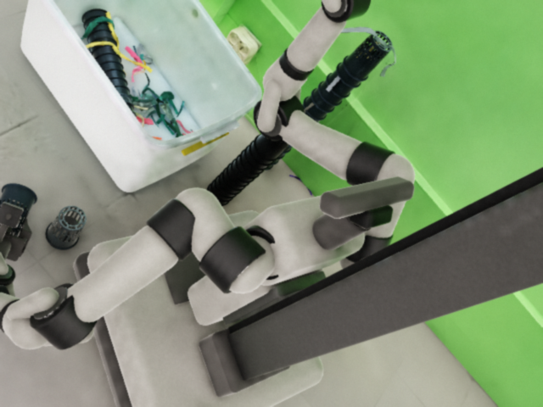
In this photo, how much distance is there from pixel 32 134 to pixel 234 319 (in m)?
0.753

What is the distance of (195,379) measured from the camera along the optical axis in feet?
3.873

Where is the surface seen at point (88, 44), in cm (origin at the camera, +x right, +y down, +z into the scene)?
(-51.0, -44.4, 154.2)

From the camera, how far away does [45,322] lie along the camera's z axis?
0.828 meters

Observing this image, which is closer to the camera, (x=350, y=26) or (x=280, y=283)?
(x=280, y=283)

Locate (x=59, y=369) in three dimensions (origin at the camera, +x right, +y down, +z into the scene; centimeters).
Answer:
(-47.4, 37.2, 123.8)

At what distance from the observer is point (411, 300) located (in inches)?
29.61

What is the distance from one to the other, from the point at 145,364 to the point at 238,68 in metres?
0.797

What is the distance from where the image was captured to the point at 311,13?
60.38 inches

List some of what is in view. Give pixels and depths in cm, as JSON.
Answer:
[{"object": "dark slotted pot", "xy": [48, 234], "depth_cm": 133.3}, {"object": "white plastic storage box", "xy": [204, 49], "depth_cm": 153.9}]

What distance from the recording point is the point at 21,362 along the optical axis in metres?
1.205

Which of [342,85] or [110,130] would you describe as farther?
[342,85]

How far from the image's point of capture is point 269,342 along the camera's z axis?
3.418 feet

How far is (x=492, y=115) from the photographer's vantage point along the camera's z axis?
1.402 metres

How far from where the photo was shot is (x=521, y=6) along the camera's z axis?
4.042 ft

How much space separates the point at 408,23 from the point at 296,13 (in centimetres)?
33.1

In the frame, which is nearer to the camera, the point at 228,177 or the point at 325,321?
the point at 325,321

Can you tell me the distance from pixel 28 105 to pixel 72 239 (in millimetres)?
406
